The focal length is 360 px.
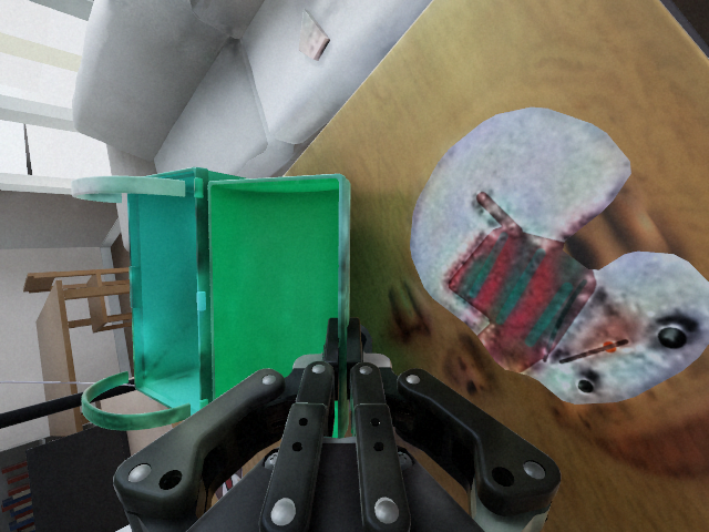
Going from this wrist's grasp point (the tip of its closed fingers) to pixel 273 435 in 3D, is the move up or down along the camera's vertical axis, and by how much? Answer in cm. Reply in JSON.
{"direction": "down", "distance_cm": 3.1}

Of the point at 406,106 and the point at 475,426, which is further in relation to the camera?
the point at 406,106

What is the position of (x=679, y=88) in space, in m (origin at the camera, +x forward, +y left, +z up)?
(0.110, -0.098, 0.054)

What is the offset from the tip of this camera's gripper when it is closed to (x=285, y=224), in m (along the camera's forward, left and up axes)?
(0.022, 0.035, 0.059)

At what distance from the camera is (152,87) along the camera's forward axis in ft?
4.60

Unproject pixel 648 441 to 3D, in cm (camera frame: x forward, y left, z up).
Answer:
(12.1, -9.8, -5.8)

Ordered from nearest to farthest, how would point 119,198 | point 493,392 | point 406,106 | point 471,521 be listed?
point 471,521 < point 493,392 < point 406,106 < point 119,198

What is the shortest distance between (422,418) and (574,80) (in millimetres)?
135

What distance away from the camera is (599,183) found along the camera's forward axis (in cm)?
12.5

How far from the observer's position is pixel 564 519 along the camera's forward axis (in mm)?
140

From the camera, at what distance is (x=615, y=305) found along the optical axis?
124 millimetres

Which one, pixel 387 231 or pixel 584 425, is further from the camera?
pixel 387 231

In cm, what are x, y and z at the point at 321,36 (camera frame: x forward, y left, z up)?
(91.8, 8.3, 58.2)

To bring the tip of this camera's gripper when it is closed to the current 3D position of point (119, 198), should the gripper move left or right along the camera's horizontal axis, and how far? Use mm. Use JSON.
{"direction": "left", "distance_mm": 143}

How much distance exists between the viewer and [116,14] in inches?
45.89

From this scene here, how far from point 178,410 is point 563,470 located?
179 mm

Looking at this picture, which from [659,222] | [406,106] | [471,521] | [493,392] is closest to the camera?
[471,521]

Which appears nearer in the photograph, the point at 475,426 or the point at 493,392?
the point at 475,426

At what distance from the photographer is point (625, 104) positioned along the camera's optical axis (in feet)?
0.39

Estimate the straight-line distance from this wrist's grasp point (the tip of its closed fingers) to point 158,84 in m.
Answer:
1.59

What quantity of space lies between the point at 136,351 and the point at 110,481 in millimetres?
1289

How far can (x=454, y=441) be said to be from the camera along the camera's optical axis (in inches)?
4.84

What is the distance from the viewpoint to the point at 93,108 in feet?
4.93

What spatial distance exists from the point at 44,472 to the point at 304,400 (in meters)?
1.37

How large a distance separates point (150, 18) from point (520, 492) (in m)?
1.55

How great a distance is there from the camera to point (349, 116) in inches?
7.91
